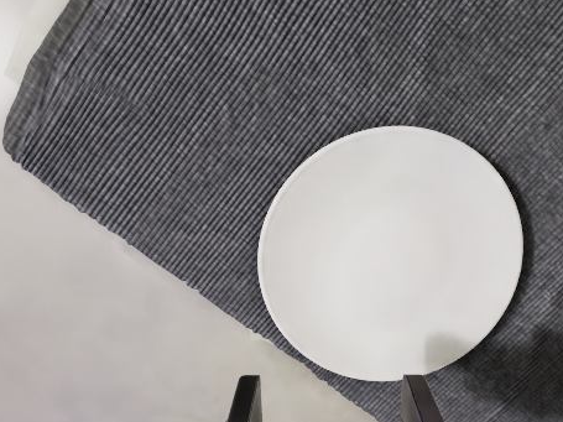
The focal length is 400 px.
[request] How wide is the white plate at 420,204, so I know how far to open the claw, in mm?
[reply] 139
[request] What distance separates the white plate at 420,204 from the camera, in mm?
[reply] 211
